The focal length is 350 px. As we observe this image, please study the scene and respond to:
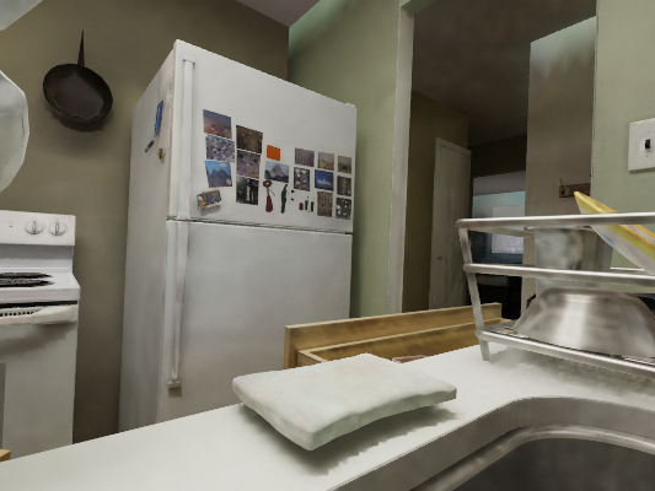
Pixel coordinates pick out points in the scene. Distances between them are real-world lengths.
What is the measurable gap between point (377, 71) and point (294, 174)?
2.317 feet

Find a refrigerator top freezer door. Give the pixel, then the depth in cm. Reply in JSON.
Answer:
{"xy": [245, 172], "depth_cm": 121.0}

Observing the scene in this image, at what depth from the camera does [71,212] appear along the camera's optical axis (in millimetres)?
1568

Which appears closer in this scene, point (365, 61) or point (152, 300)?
point (152, 300)

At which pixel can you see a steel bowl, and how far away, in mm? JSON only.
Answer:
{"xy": [607, 322], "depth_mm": 271}

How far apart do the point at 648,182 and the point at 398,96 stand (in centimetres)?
95.9

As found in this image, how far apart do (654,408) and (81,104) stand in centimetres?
203.3

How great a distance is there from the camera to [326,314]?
56.80 inches

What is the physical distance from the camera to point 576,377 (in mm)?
284

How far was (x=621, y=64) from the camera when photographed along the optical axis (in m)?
0.93

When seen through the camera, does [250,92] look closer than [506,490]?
No

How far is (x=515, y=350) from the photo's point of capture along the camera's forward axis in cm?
35.9

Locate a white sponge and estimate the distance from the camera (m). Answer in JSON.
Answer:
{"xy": [294, 395], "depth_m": 0.171}

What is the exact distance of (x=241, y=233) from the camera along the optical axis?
120.5 cm

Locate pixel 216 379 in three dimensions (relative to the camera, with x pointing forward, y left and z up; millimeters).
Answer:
(1155, 365, -443)

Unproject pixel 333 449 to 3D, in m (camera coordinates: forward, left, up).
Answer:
(0.163, -0.003, -0.095)

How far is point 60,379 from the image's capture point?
3.281 feet

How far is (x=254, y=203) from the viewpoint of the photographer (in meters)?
1.24

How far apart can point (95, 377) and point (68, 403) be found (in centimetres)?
72.1

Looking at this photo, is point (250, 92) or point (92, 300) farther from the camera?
point (92, 300)
